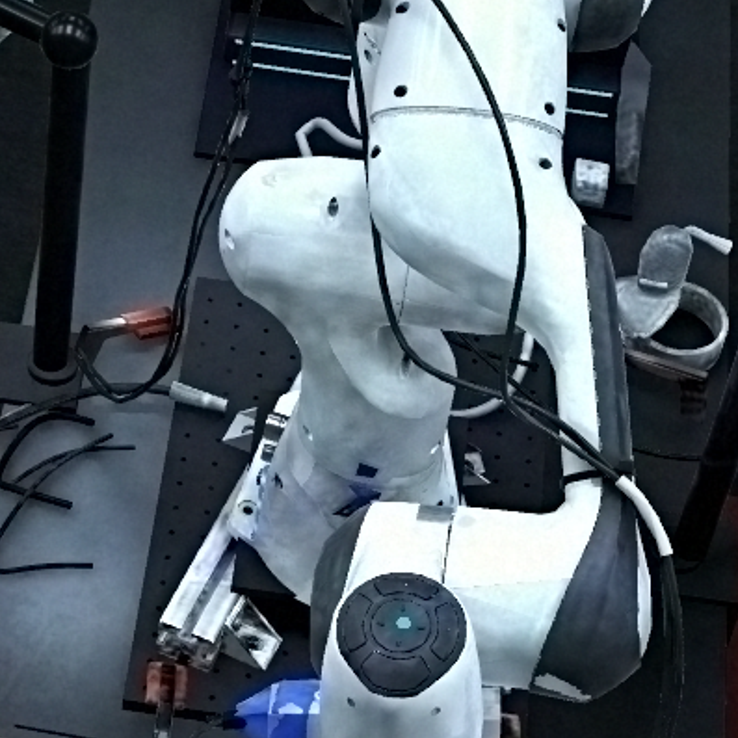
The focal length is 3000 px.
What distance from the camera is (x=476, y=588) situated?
162.1cm

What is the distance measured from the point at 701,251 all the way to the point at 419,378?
23.70 inches

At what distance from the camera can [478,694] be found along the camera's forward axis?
1.581 m

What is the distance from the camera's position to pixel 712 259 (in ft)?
8.720

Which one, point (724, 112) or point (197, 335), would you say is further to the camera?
point (724, 112)

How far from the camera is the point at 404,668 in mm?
1541

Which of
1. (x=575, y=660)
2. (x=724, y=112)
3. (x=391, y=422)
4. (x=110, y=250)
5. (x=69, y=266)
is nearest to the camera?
(x=575, y=660)

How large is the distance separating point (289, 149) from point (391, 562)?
3.662 feet

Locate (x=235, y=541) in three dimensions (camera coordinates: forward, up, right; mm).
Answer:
(2328, -134, -104)

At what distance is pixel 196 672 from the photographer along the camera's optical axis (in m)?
2.277

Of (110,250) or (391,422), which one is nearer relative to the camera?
(391,422)

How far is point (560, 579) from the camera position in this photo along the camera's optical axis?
1618 millimetres

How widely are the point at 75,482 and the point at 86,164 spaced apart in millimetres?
363

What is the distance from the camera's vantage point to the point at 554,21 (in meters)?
1.677

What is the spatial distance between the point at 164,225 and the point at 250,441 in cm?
27.4

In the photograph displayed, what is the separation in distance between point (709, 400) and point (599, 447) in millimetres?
918

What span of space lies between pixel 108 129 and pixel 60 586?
515 mm

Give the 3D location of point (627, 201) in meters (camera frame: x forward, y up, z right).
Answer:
(2.680, 0.149, 0.230)

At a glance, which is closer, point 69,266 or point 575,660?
point 575,660

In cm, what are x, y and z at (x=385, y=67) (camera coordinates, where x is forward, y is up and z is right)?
(167.9, 16.8, 0.9)

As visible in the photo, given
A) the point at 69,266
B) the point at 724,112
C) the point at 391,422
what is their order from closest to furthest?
the point at 391,422
the point at 69,266
the point at 724,112

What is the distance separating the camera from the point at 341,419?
213.9 centimetres

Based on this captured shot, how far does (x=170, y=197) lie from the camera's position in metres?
2.627
